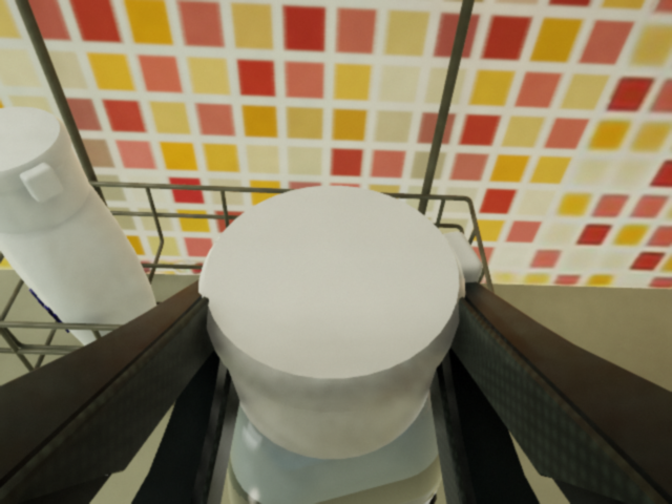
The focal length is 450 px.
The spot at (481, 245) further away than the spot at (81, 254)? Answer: yes
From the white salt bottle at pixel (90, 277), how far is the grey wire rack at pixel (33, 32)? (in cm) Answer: approx 12.0 centimeters
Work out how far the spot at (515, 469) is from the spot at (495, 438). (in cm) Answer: Looks like 0.5 centimeters.
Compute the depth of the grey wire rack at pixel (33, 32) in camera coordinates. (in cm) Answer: That's 21.3 centimeters.
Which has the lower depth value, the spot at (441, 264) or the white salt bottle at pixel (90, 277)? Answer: The spot at (441, 264) sits closer.
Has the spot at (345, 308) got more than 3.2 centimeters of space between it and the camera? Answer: yes
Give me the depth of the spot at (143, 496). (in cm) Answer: 7.0 centimeters or so.
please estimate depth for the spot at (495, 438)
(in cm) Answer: I'd estimate 7.4 centimeters.
